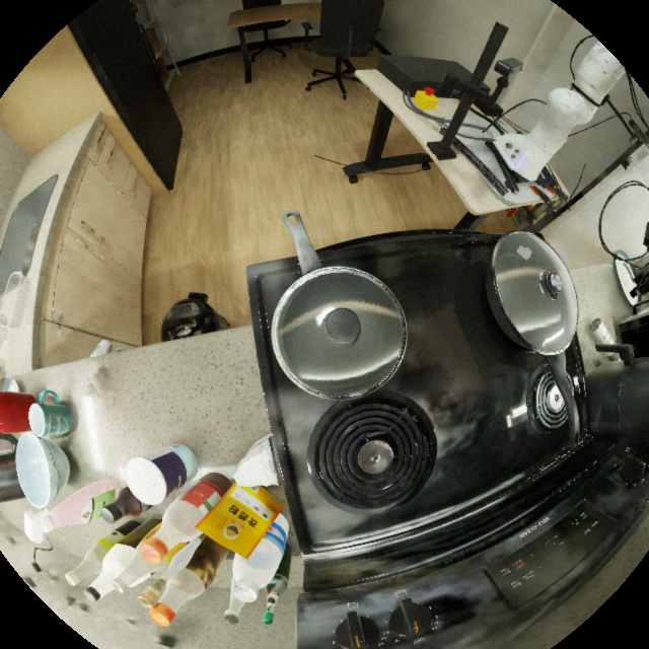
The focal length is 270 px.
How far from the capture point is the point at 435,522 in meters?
0.39

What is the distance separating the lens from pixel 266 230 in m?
1.53

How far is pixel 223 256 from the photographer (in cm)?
148.5

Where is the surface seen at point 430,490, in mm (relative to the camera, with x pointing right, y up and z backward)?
(199, -311, -418)

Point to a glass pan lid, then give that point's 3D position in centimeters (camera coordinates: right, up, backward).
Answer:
[525,298], at (37.1, 4.8, -40.6)

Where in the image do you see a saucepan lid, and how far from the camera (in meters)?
(326, 345), 0.362 meters

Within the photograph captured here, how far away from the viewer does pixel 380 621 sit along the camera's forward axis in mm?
187

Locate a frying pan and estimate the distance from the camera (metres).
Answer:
(555, 362), 0.401 metres

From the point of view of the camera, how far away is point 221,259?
4.857 ft

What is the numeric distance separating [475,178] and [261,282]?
77.4cm

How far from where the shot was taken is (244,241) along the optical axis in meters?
1.51

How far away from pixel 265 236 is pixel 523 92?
202.7cm

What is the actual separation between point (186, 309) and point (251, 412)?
80.8 cm

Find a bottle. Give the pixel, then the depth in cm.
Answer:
[214,486], 39.6 cm

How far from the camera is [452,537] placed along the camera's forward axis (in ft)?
1.12

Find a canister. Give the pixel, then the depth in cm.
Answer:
[181, 466], 39.9 cm

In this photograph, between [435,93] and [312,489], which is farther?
[435,93]

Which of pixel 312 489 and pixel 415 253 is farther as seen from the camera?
pixel 415 253

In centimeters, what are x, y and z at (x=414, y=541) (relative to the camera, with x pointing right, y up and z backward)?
(16.5, -39.9, -37.2)

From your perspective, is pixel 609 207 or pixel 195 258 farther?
pixel 195 258

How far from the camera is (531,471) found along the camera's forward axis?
410 millimetres

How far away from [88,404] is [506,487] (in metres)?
0.97
